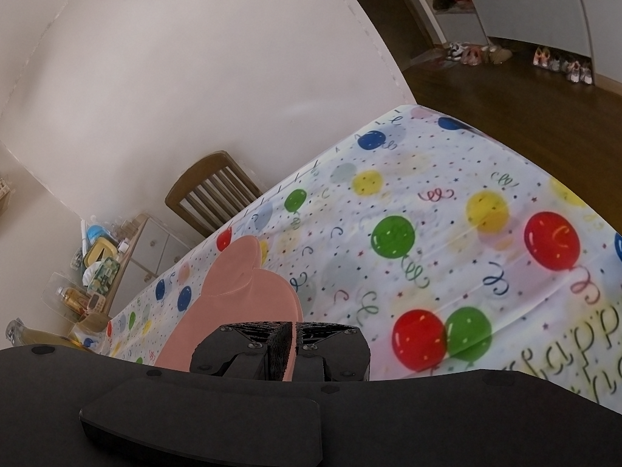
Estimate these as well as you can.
The z-distance from the camera to pixel (206, 303) is 226 millimetres.
In this image, pixel (232, 270) is behind pixel (542, 391) by roughly 233 millimetres.
The estimated depth of pixel (239, 249) from the camera is 255 millimetres.
With pixel (256, 356) set to zero depth, pixel (220, 279) sits at 172 millimetres.
